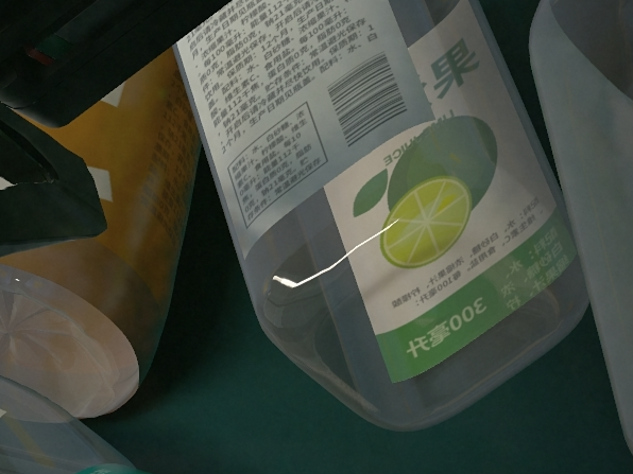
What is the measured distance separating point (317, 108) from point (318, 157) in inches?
0.48

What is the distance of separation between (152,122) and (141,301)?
0.136 ft

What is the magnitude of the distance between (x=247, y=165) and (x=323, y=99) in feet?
0.06

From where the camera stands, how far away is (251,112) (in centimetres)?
61.0

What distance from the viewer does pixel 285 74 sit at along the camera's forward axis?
610 millimetres

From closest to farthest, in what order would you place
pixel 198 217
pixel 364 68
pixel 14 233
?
1. pixel 14 233
2. pixel 364 68
3. pixel 198 217

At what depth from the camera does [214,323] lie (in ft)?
2.22

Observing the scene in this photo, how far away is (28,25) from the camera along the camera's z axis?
48.7cm

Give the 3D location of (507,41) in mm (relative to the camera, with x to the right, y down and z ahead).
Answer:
(40, -41, 665)

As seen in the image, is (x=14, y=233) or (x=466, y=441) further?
(x=466, y=441)

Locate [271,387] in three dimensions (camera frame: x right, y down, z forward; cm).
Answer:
(-0.9, 3.1, 65.2)

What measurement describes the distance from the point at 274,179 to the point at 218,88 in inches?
1.34

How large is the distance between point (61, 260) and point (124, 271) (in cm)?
1.5

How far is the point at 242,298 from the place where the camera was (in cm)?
67.5

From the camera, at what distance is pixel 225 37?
24.72 inches

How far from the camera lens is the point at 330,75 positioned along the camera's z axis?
601 mm

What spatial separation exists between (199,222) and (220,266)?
0.02 metres

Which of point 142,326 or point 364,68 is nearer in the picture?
point 364,68

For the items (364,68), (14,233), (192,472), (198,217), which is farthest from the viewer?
(198,217)

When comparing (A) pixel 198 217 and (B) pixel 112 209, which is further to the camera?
(A) pixel 198 217

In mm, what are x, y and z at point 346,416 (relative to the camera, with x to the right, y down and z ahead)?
(6, 36, 632)

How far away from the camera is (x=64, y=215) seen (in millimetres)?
577

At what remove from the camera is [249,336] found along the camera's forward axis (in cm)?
66.6
